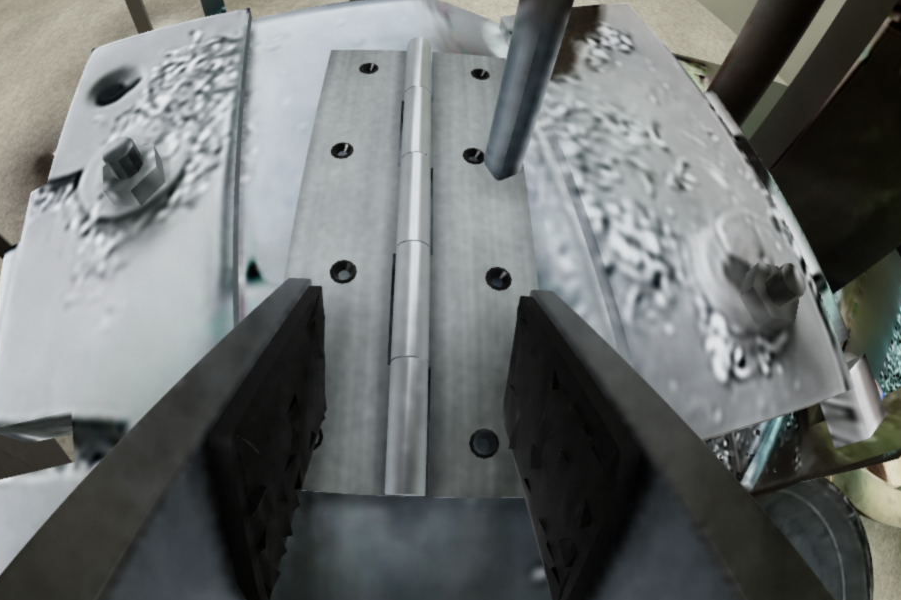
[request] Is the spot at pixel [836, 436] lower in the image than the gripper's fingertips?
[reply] Yes.
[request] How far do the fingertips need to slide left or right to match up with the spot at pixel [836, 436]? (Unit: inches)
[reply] Right 5.0 in.
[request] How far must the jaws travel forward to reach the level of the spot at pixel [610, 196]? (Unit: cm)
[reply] 4.2 cm.
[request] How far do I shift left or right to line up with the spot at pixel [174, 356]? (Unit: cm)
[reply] Left 5.1 cm.
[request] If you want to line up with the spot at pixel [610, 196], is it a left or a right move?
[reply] Right.
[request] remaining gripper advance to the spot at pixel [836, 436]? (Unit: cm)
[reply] 1.0 cm.
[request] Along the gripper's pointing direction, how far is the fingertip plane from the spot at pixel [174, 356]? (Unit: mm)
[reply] 9 mm.
